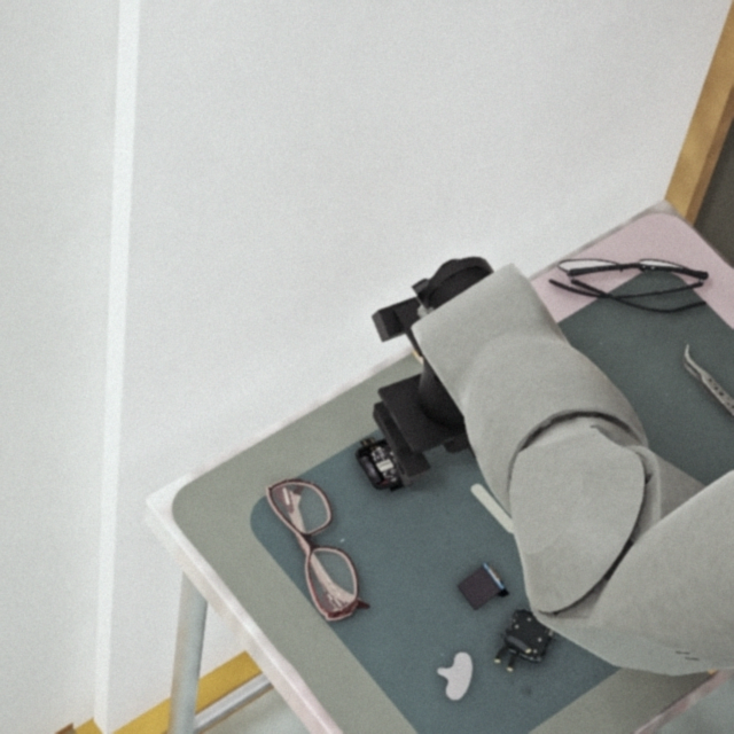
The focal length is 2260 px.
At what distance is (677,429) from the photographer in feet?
6.454

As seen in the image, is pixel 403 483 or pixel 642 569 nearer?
pixel 642 569

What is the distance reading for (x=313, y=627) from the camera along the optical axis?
5.945 ft

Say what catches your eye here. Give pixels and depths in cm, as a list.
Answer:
- dark display module (473, 591): 184.3 cm
- red eyeglasses (330, 562): 182.5 cm
- black eyeglasses (593, 265): 203.3 cm
- curved metal tweezers (701, 377): 200.1 cm

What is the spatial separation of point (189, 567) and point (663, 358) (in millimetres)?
473

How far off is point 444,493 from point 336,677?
7.87 inches

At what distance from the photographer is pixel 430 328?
1.617 metres

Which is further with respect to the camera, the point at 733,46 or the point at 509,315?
the point at 733,46

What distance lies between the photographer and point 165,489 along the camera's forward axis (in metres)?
1.873

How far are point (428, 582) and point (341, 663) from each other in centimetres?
10.7

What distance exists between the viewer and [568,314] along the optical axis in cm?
202.7

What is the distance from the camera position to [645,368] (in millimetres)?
2002

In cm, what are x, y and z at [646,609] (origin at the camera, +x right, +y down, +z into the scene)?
(14.9, 12.9, 120.2)

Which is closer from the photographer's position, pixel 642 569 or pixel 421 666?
pixel 642 569

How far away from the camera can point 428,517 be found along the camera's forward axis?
6.184ft

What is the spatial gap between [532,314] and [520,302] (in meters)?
0.019

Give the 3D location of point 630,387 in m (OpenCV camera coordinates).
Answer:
(0.232, 0.018, 1.988)

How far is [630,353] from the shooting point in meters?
2.010
